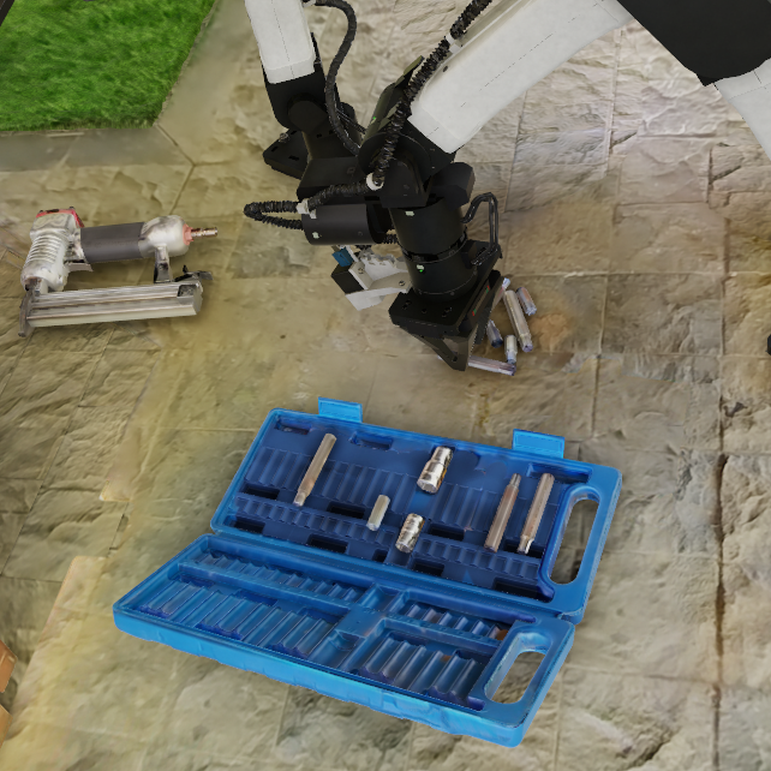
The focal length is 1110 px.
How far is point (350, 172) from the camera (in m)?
0.90
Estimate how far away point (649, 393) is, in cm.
95.4
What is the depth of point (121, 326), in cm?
120.0
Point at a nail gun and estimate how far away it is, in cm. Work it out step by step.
Pixel: (66, 235)
Edge pixels: (21, 270), (213, 278)
Apparent span = sqrt((213 - 21)**2 + (278 - 270)**2) = 192 px
Actual span ~ 21.9 cm
Depth = focal length * actual span / apparent span = 1110 * 21.9 / 192 = 126.6 cm
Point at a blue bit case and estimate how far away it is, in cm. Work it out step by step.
Pixel: (278, 583)
Edge pixels: (223, 498), (584, 609)
Apparent span = sqrt((584 - 223)**2 + (609 - 498)**2) = 378 px
Actual span ~ 32.0 cm
Depth = focal length * actual span / apparent span = 1110 * 32.0 / 378 = 94.0 cm
